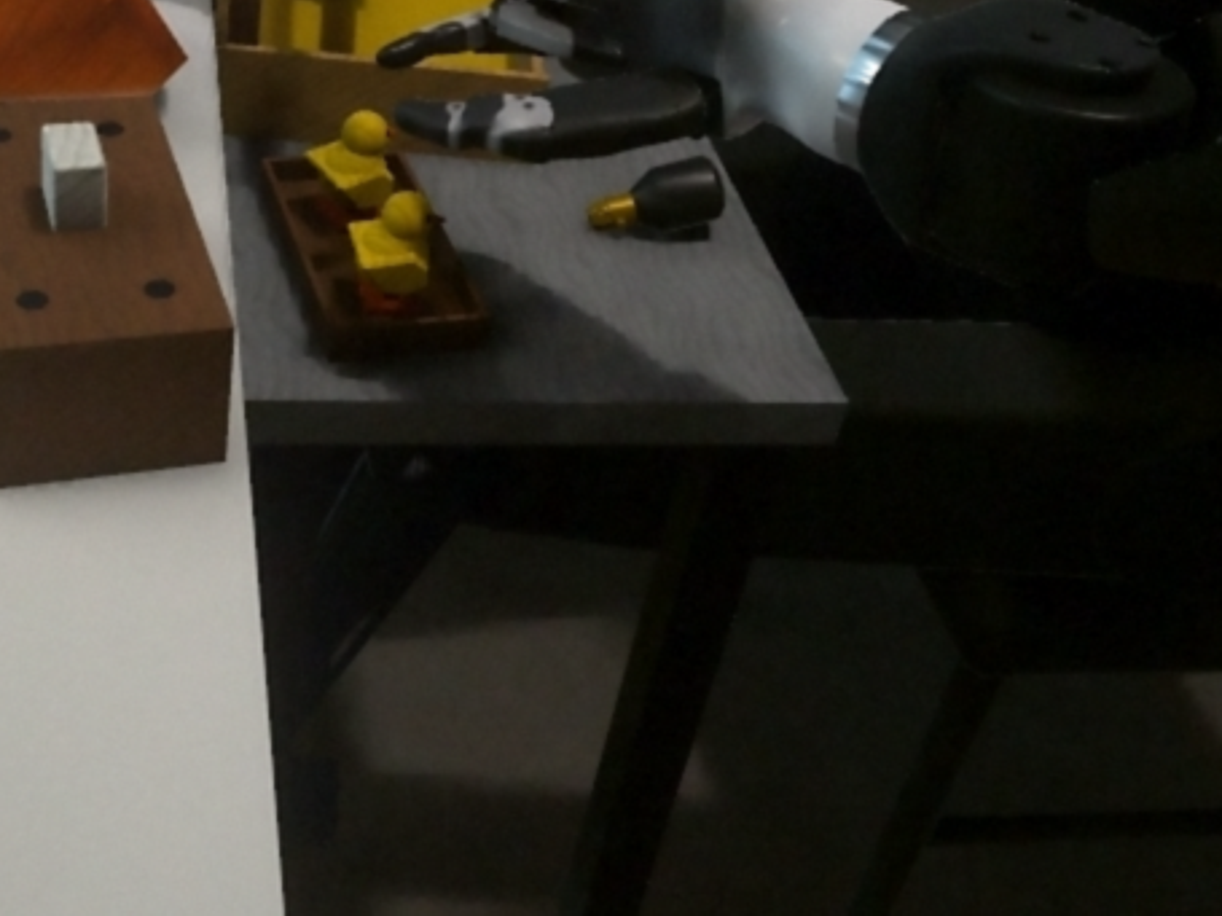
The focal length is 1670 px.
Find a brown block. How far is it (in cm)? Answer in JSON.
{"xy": [73, 259], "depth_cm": 48.6}
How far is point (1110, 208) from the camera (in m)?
0.469
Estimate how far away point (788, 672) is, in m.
1.447
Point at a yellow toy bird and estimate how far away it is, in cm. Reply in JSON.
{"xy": [355, 165], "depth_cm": 68.6}
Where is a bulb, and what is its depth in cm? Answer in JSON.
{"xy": [686, 189], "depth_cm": 71.7}
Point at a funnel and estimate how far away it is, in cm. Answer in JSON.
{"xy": [12, 17], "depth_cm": 59.7}
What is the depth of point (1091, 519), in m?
0.930
